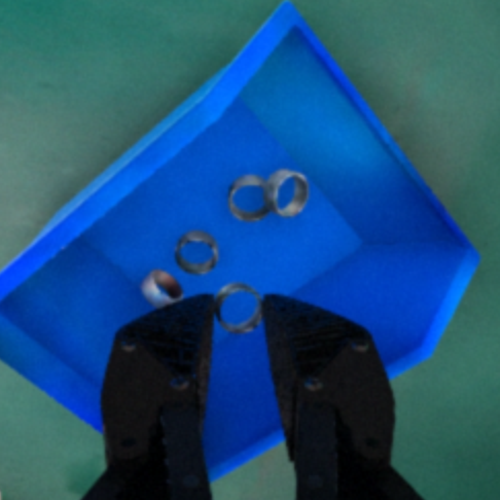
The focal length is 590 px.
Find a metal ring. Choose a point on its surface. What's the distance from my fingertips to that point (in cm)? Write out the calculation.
Where the fingertips would meet: pixel (238, 304), depth ≈ 22.1 cm
Metal ring: pixel (250, 326), depth ≈ 21.8 cm
Ahead = object depth - fingertip depth = 21.8 - 22.1 = -0.3 cm
Right of the fingertips ≈ 0.4 cm
Down from the fingertips ≈ 0.8 cm
Total distance = √(ahead² + right² + down²) = √((-0.3)² + 0.4² + 0.8²) = 0.9 cm
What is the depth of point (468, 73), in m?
0.217
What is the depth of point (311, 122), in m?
0.207
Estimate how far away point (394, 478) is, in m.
0.125
